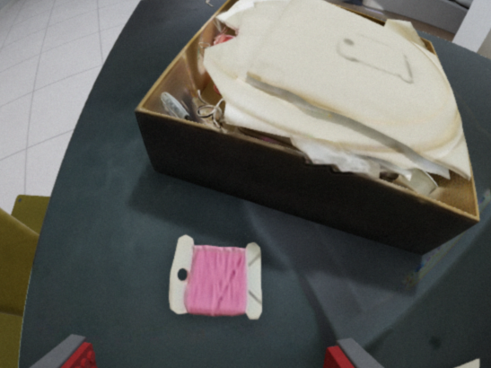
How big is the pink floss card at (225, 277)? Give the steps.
Physical size ~ 4.2 cm
Edges: (170, 273), (261, 280)
Apparent size = sqrt((261 - 170)**2 + (280 - 273)**2) = 91 px
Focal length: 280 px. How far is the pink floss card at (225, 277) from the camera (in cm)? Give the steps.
Distance = focal length * physical size / apparent size = 280 * 4.2 / 91 = 12.9 cm
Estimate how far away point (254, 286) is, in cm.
12.1
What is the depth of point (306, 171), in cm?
10.8
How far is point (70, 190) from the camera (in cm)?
14.8
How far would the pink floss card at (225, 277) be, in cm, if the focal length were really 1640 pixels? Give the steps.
Distance = focal length * physical size / apparent size = 1640 * 4.2 / 91 = 75.7 cm
